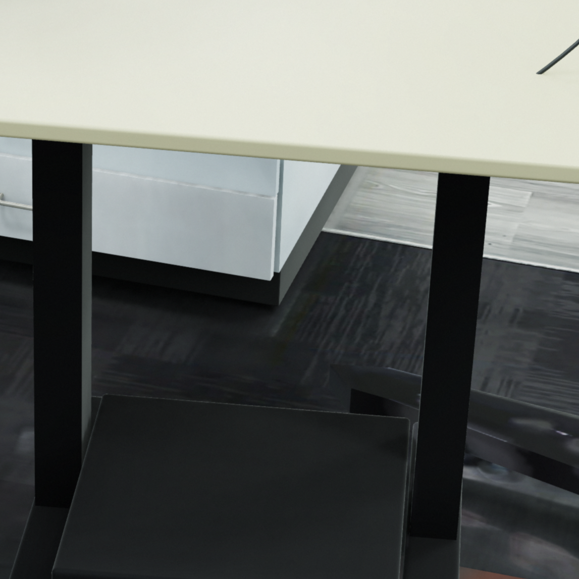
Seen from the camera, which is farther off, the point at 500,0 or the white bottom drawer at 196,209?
the white bottom drawer at 196,209
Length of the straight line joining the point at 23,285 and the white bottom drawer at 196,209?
0.37 metres
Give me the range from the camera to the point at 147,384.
3.64 metres
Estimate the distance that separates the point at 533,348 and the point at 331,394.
0.36 metres
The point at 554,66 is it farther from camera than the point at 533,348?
no
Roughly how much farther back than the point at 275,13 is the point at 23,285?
1.21 metres
